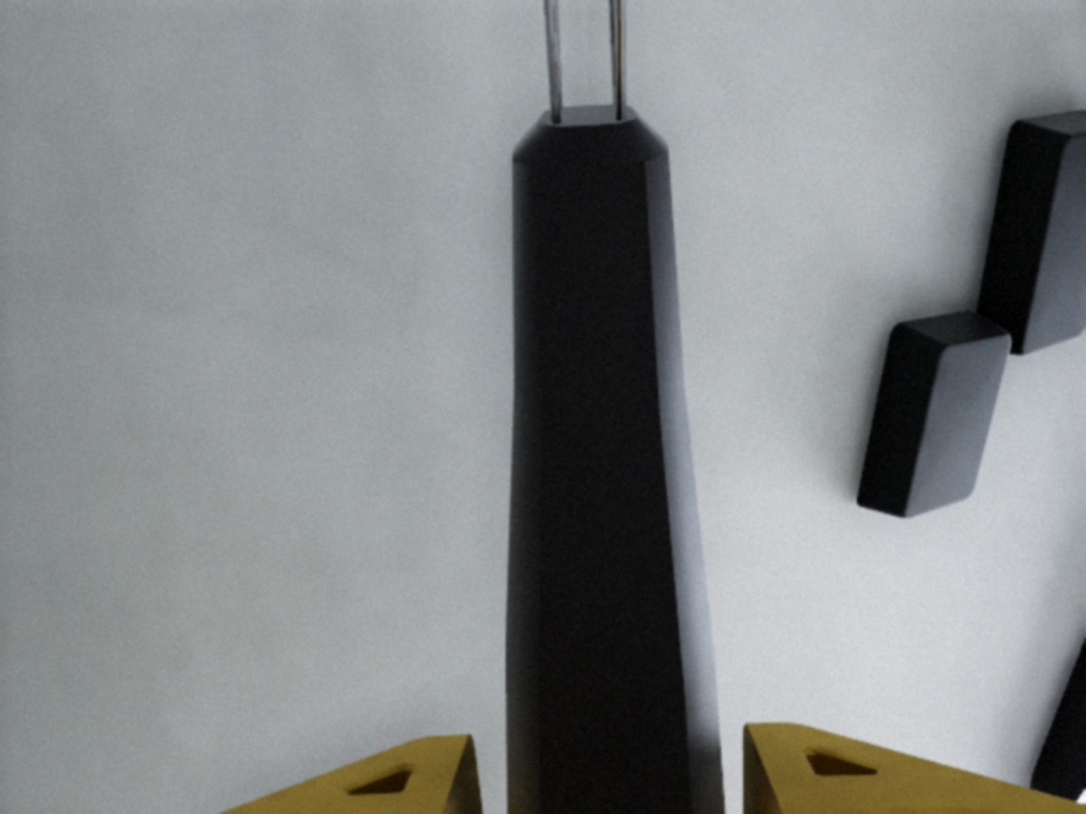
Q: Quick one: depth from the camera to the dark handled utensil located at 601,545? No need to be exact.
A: Close to 7cm.
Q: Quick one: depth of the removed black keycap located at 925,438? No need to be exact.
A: Close to 13cm.
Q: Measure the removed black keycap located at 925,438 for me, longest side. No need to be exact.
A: It measures roughly 3cm.
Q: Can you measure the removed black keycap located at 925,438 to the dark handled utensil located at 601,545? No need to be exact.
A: Estimated: 8cm.
